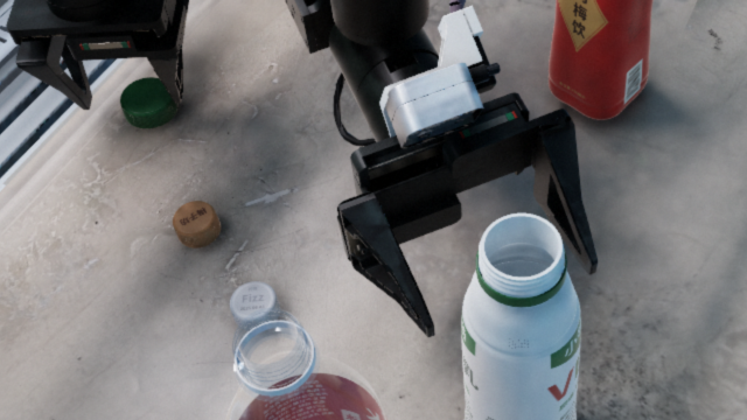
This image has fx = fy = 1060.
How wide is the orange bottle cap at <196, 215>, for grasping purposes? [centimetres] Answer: 2.9 centimetres
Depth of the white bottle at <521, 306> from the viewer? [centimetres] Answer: 45.6 centimetres
